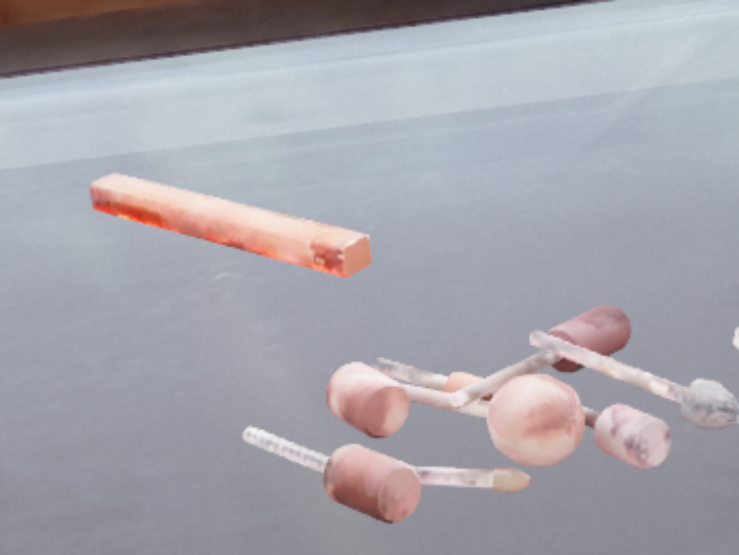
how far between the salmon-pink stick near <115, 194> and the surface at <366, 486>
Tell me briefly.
It comes to 0.16 m.
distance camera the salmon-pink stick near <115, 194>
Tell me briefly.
Roughly 0.43 m from the viewpoint.
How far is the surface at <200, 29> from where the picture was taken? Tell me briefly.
Roughly 0.58 m.
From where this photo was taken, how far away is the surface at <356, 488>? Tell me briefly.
Its depth is about 0.30 m.
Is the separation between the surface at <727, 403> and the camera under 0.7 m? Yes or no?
yes
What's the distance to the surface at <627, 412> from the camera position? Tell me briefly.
Its depth is about 0.31 m.
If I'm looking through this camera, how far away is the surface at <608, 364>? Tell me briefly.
Maybe 0.33 m.
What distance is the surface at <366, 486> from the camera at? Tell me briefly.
The surface at <366, 486> sits about 0.30 m away.
